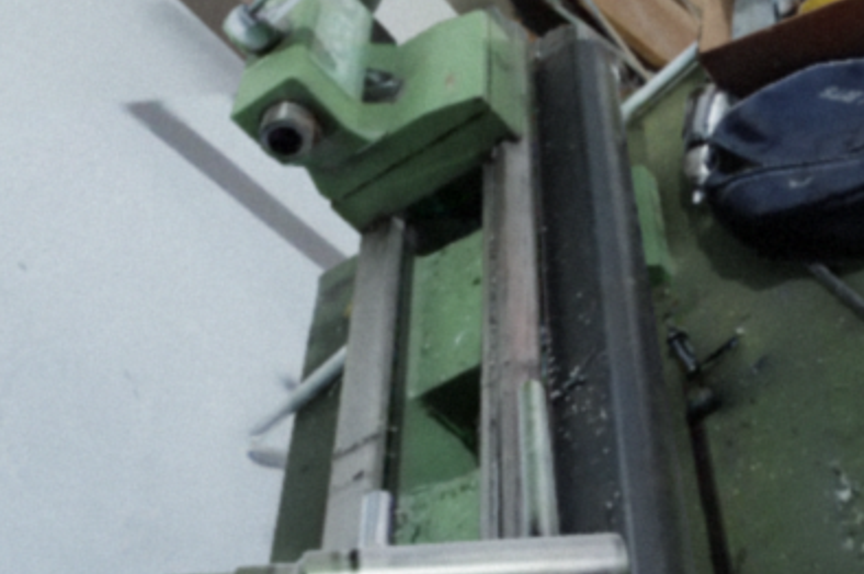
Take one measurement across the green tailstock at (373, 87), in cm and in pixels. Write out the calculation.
Actual span ≈ 16.4 cm
Edges: (238, 6), (491, 157)
Span in the image = sqrt((491 - 238)^2 + (157 - 6)^2) = 295 px
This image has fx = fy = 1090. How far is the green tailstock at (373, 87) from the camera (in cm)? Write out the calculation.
Distance from the camera = focal length * actual span / span in the image = 1090 * 16.4 / 295 = 60.6 cm
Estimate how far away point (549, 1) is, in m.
1.13
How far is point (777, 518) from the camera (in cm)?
57.9
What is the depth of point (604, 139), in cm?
63.5
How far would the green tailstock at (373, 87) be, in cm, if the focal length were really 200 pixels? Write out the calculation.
Distance from the camera = focal length * actual span / span in the image = 200 * 16.4 / 295 = 11.1 cm
